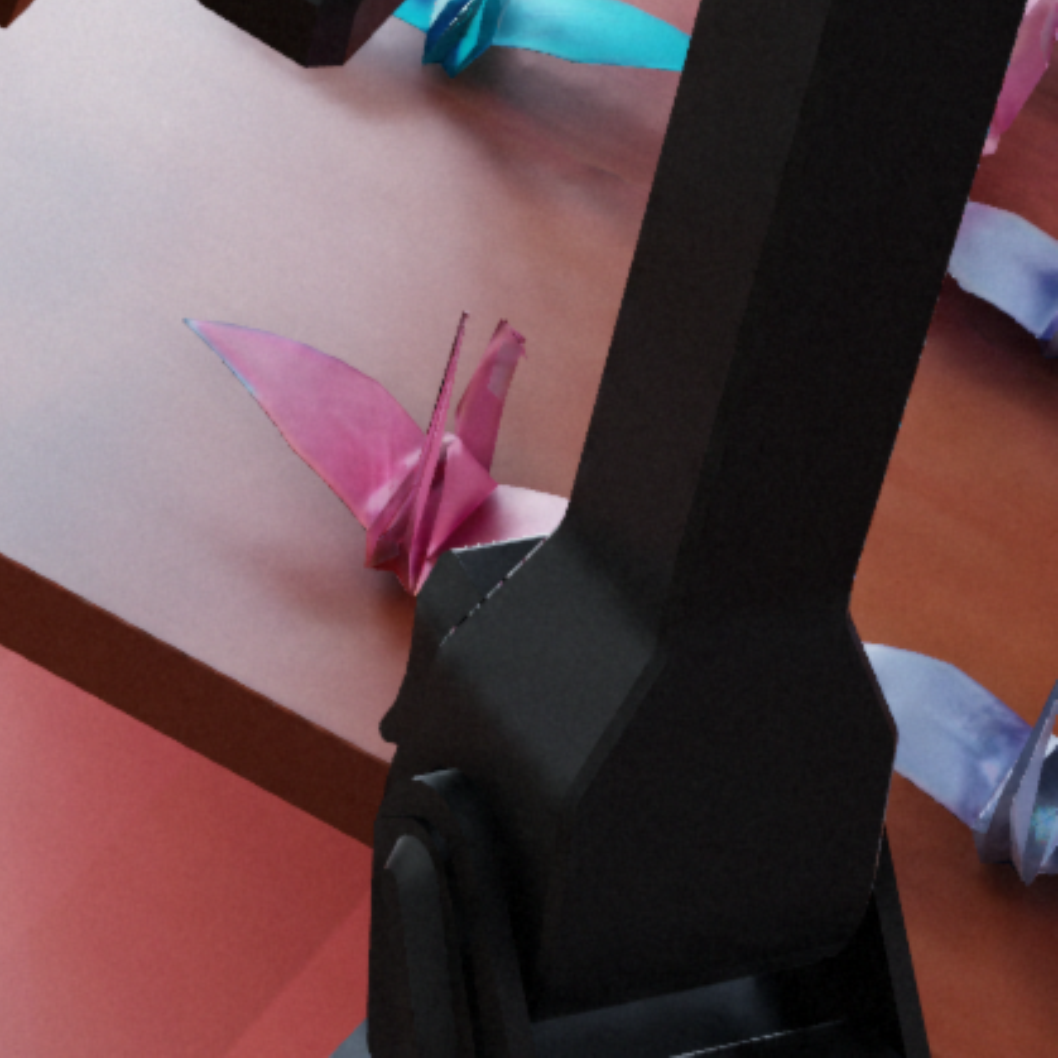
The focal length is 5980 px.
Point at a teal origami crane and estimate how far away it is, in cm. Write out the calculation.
Pixel: (587, 29)
Opposite edges: (409, 22), (668, 22)
Size in the image = 668 - 409 = 259 px
True size ≈ 6.3 cm
Distance from the camera = focal length × true size / size in the image = 5980 × 6.3 / 259 = 145.5 cm
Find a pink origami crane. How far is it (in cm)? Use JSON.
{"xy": [405, 503], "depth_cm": 124.6}
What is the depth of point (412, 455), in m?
1.273
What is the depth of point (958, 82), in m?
0.937
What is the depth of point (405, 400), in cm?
131.3
